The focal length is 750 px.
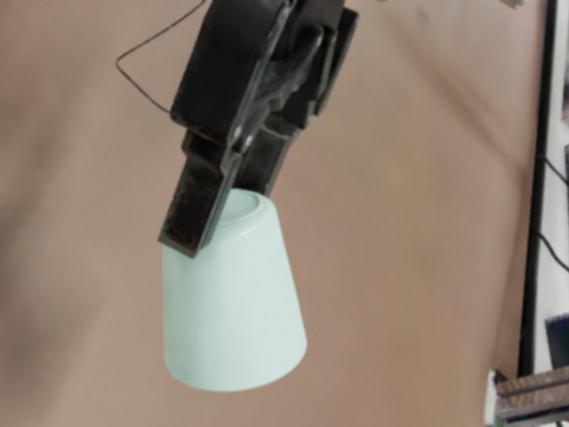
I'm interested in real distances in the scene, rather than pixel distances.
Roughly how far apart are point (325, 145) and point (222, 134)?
56.4 cm

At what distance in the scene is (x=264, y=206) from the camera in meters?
0.368

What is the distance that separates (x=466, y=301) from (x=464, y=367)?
9.0 centimetres

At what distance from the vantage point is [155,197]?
0.645m

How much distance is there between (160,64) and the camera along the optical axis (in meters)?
0.710

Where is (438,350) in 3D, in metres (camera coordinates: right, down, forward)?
(0.172, 0.153, 0.844)

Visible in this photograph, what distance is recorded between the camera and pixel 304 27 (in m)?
0.322

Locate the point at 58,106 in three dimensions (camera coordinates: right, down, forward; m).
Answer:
(-0.185, -0.088, 0.610)

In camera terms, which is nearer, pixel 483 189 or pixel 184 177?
pixel 184 177

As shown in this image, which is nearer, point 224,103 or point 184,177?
point 224,103

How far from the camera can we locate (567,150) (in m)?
1.319

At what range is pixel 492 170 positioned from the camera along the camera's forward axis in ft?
3.616

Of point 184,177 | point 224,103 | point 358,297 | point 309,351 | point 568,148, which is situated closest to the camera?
point 224,103

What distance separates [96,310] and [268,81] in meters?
0.310

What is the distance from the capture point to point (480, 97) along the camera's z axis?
116.7 centimetres

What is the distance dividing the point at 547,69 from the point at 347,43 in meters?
1.155

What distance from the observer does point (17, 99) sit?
0.585 metres

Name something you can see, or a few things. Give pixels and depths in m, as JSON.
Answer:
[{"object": "pale green cup", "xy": [256, 316], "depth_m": 0.362}]
